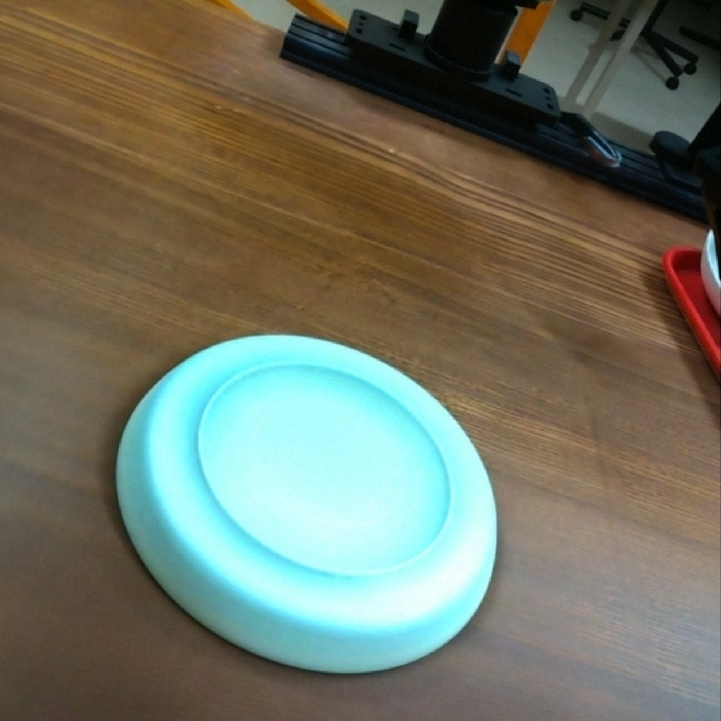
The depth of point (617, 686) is 0.379 metres.
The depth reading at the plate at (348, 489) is 0.377 metres.
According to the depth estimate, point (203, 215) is 0.526 metres from the camera.
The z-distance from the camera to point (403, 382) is 0.443 metres.
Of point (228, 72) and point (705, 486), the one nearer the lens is point (705, 486).
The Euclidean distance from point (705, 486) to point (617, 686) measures 0.172 metres.
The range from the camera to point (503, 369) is 0.520 metres.
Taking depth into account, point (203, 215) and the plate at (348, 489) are 0.229 metres apart.
